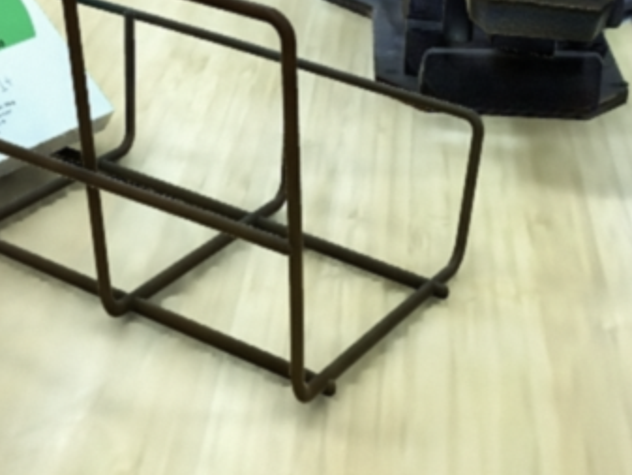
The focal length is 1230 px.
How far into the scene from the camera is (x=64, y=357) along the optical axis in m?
0.337

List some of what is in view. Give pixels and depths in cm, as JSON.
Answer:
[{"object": "dark wire basket", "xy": [300, 380], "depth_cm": 31.0}]

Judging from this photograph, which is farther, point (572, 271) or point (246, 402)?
point (572, 271)

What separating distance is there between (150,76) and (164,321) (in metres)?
0.184

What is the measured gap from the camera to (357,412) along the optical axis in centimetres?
32.1

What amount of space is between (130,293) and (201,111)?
141mm

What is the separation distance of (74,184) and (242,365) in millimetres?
119

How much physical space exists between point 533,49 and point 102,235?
0.673ft

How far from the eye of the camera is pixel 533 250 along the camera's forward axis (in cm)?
39.6

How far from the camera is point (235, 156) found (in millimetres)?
446

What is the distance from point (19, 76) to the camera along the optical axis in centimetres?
41.7

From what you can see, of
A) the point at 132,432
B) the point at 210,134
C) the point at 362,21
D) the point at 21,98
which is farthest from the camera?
the point at 362,21

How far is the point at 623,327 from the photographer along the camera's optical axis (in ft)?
1.181

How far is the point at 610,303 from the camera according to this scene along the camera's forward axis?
371 mm

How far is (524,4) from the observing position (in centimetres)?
40.2

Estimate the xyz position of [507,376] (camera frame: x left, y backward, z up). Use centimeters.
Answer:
(-5.2, -33.7, -3.8)

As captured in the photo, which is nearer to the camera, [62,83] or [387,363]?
[387,363]

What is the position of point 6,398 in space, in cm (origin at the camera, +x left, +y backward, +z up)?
(8.0, -32.0, -4.2)
